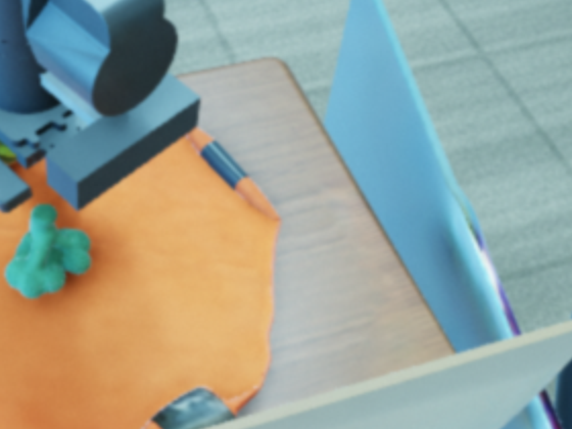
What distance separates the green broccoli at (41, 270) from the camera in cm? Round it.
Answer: 58 centimetres
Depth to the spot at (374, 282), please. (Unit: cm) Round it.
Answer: 64 centimetres
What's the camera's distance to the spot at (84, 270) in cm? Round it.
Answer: 60 centimetres
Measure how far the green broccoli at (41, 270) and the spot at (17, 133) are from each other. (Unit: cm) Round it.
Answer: 10 centimetres
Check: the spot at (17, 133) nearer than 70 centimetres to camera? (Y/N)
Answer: Y
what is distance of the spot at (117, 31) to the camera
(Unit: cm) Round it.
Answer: 42 centimetres
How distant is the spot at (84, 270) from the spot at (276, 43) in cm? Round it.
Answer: 138 centimetres
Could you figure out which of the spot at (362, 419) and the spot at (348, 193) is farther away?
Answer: the spot at (348, 193)
